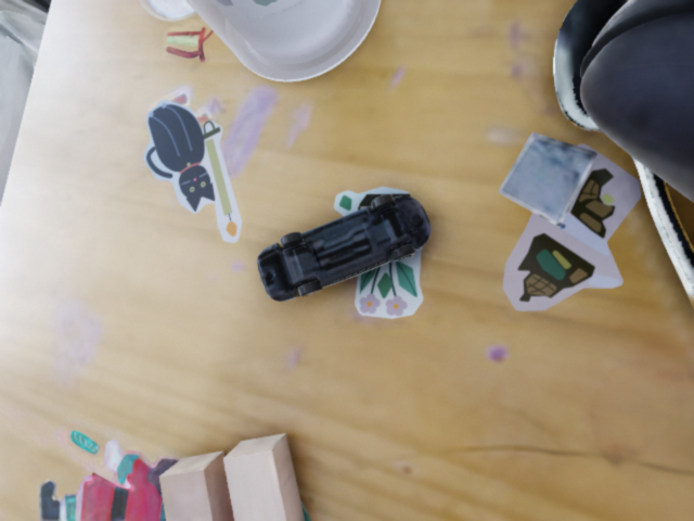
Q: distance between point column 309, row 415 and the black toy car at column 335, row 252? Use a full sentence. Point column 309, row 415 and the black toy car at column 335, row 252 are 7.9 centimetres apart.
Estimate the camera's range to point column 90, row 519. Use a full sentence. The distance between the lens and point column 90, row 519 is 15.7 centimetres.
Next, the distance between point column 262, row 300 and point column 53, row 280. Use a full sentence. The segment joining point column 262, row 300 and point column 53, row 280 has a length of 14.0 centimetres.
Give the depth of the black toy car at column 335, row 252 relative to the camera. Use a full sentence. From the lens, the black toy car at column 335, row 252 is about 11.9 centimetres away.
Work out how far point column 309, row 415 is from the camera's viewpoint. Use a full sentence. Along the camera's viewing axis, point column 309, row 415 is 13.6 centimetres out.
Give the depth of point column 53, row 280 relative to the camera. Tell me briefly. Point column 53, row 280 sits 17.5 centimetres from the camera.
